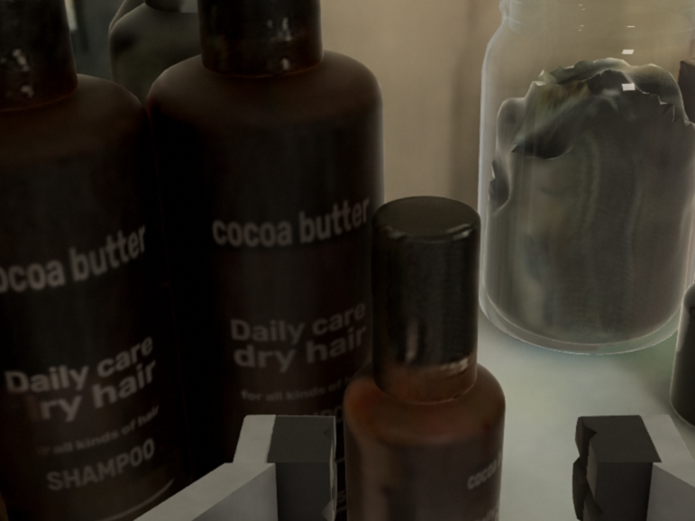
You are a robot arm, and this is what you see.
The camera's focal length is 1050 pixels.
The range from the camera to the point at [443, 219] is 9.9 in.
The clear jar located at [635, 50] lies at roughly 16.3 in from the camera.
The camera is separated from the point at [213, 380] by 11.6 in.
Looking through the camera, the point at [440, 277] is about 9.7 in away.
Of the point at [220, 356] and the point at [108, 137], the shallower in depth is the point at [108, 137].
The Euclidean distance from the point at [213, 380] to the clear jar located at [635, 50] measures 8.9 in.
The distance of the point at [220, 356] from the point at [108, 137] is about 2.8 in.
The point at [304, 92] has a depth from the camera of 10.4 in.
